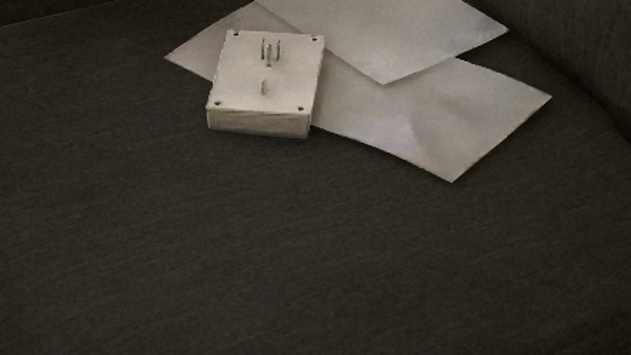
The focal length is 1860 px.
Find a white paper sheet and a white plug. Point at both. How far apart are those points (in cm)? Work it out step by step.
White paper sheet: pixel (481, 101), depth ≈ 148.8 cm
White plug: pixel (276, 100), depth ≈ 143.5 cm
Difference in the image plane ≈ 15.9 cm
Depth difference = 148.8 − 143.5 = 5.3 cm
Distance = √(difference in the image plane² + depth difference²) = √(15.9² + 5.3²) = 16.8 cm
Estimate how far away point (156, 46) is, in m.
1.519
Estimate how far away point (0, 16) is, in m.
1.564
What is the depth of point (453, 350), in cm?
123.6
